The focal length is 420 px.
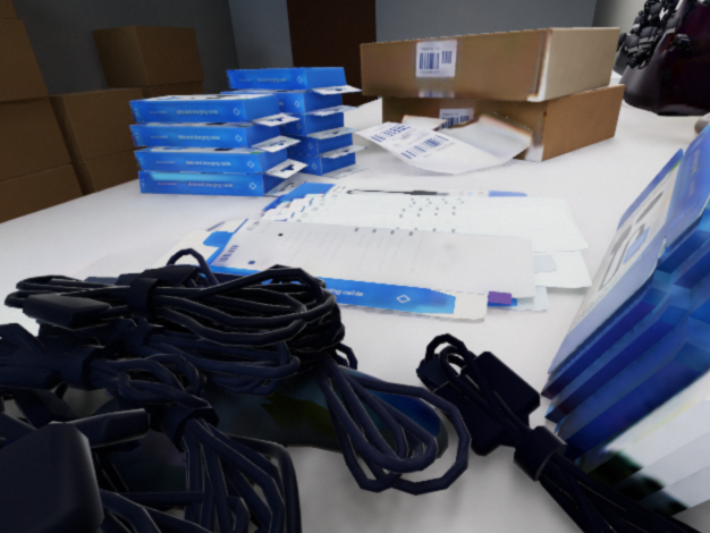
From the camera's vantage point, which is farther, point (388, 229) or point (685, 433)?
point (388, 229)

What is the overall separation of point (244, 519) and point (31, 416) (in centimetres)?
10.0

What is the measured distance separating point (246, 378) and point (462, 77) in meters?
0.476

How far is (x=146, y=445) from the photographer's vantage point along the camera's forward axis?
13.9 centimetres

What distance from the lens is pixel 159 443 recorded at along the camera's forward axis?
0.451 feet

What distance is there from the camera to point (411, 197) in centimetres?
36.3

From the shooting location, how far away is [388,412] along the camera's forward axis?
5.25 inches

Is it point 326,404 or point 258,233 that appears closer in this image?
point 326,404

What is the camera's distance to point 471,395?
0.480 feet

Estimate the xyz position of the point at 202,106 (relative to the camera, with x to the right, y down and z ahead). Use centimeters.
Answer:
(-15.7, -16.5, 43.0)

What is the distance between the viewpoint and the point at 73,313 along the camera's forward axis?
0.138 metres

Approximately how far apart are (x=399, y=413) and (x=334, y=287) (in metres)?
0.123

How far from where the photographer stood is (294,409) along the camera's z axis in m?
0.149

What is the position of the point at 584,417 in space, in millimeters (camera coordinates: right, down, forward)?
(73, 48, 133)

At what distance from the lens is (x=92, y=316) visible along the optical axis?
14.3 cm

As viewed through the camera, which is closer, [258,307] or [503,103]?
[258,307]

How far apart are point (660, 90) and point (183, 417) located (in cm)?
95.6

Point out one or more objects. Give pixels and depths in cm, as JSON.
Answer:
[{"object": "coiled cable", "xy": [45, 298], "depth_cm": 14.5}, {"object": "cable box", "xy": [186, 161], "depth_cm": 44.0}, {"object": "white label", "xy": [425, 150], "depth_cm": 48.9}, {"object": "flat carton", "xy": [566, 271], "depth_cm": 24.4}, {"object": "brown box", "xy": [537, 56], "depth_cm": 43.3}]
